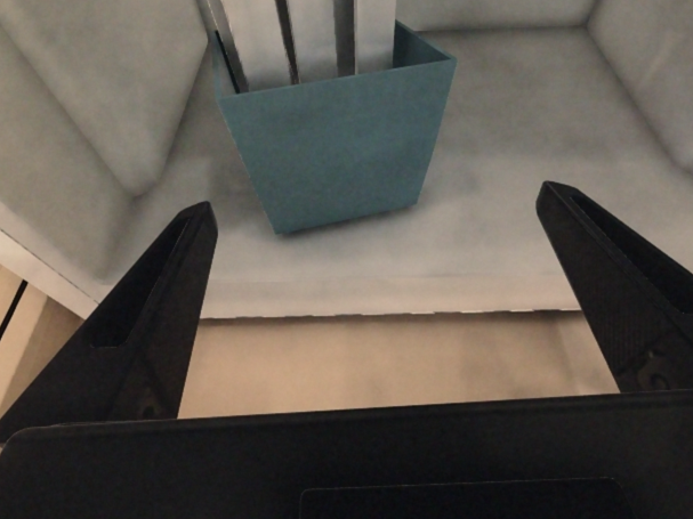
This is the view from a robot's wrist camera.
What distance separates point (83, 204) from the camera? 17.5 centimetres
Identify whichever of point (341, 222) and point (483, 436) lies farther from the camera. point (341, 222)
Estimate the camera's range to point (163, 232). 10.4 centimetres
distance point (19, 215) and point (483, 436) 17.0 centimetres
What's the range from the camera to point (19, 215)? 14.3 centimetres
